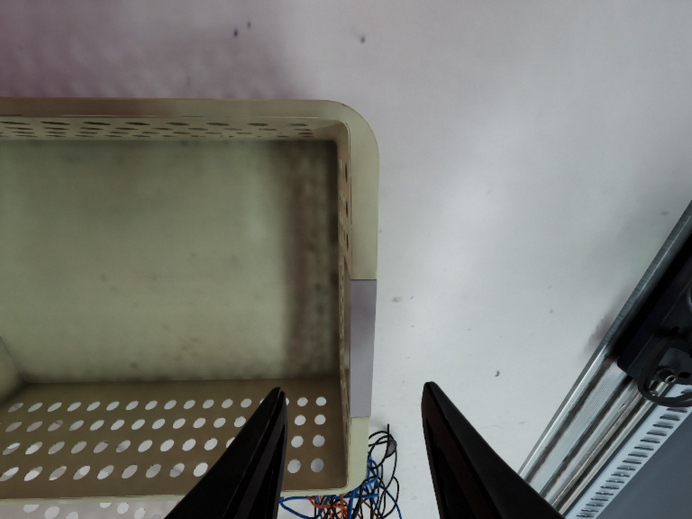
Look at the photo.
From this vantage point, how far off is the green basket at (236, 301)? A rough figure will do. Tell me briefly. Answer: Depth: 21 centimeters.
For this image, is the surface at (137, 7) less than 23 centimeters away from the camera? Answer: yes
For the surface at (323, 203) and the surface at (555, 296), which is farther from the camera? Tell me briefly. Answer: That would be the surface at (555, 296).
Which is closest to the camera between the surface at (437, 422) and the surface at (645, 483)? Tell me briefly. Answer: The surface at (437, 422) is in front.
Please give distance of the surface at (359, 475) from the green basket at (236, 301). A rough figure will do. Tell me briefly. Answer: Best guess: 14 centimeters.
